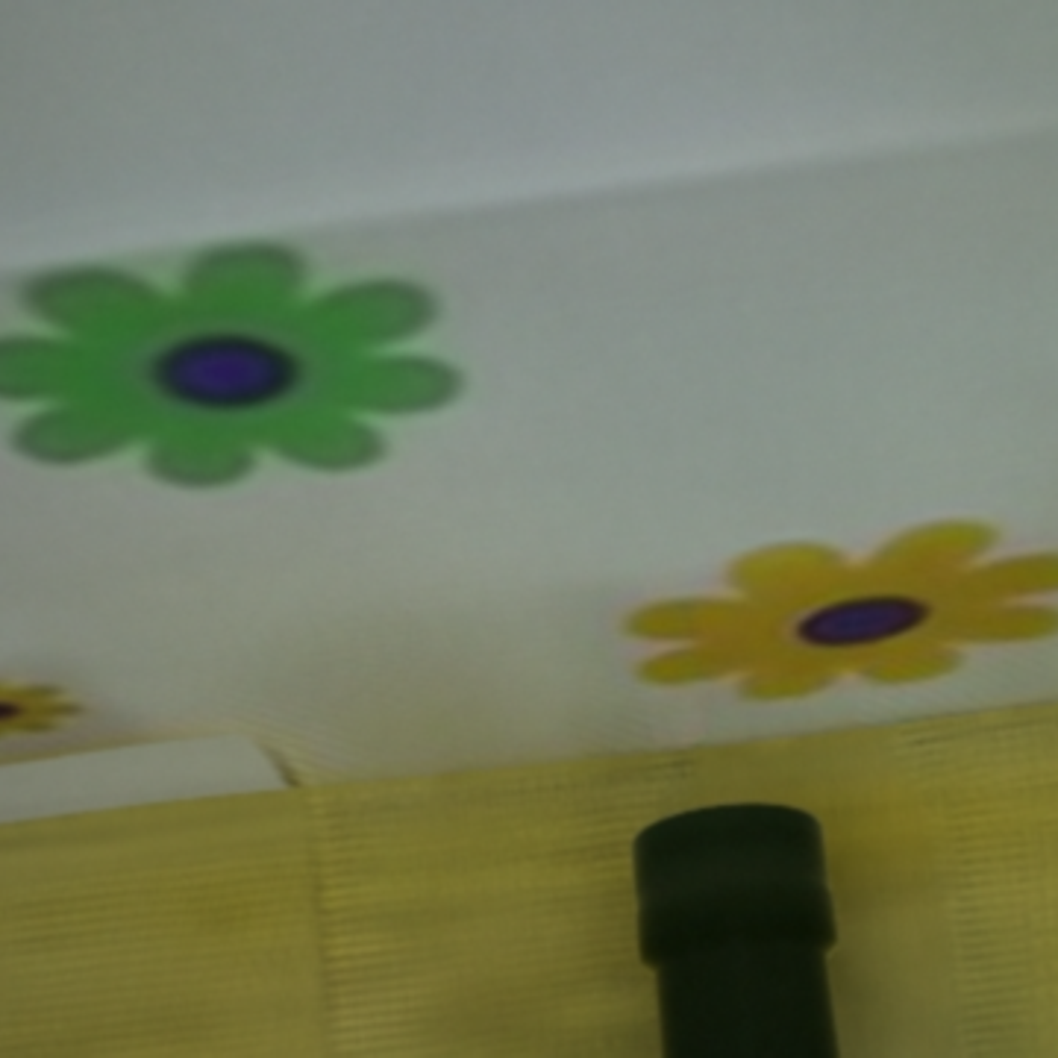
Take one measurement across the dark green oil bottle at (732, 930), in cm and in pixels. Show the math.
Real size ≈ 3.2 cm
Edges: (635, 933), (837, 928)
Size in pixels = √((837 - 635)² + (933 - 928)²) = 202 px
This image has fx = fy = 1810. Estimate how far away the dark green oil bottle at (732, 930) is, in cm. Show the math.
Distance = focal length · real size / size in pixels = 1810 · 3.2 / 202 = 28.7 cm
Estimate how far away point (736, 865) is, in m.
0.280
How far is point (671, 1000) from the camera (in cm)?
27.9
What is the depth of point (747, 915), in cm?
27.6
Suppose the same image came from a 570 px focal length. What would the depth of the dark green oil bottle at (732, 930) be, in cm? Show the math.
Distance = focal length · real size / size in pixels = 570 · 3.2 / 202 = 9.0 cm
